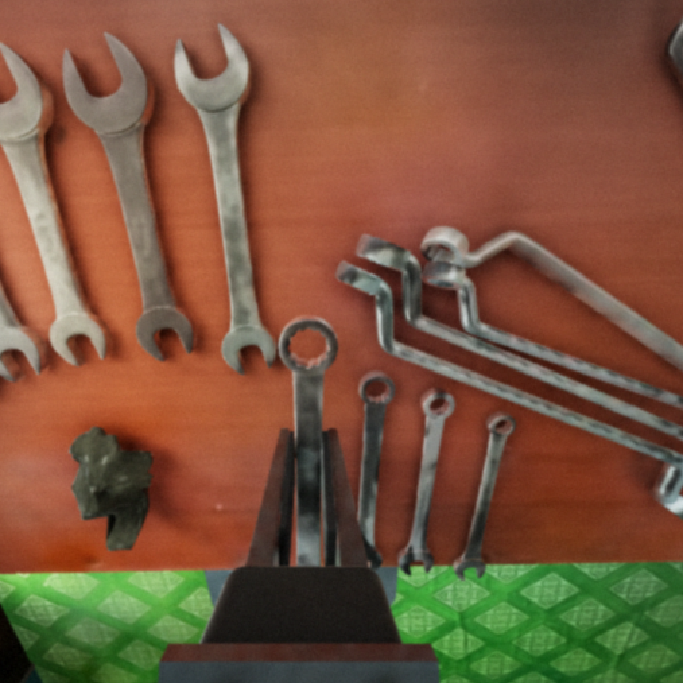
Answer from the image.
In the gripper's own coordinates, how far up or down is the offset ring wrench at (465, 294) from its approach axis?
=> 73 mm up
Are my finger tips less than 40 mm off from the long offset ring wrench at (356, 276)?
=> no
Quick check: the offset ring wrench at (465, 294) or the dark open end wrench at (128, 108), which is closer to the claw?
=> the offset ring wrench
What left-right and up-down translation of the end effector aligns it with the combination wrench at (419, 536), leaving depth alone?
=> 73 mm to the right, 88 mm down
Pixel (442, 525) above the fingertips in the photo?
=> no
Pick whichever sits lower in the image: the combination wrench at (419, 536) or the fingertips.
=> the combination wrench at (419, 536)
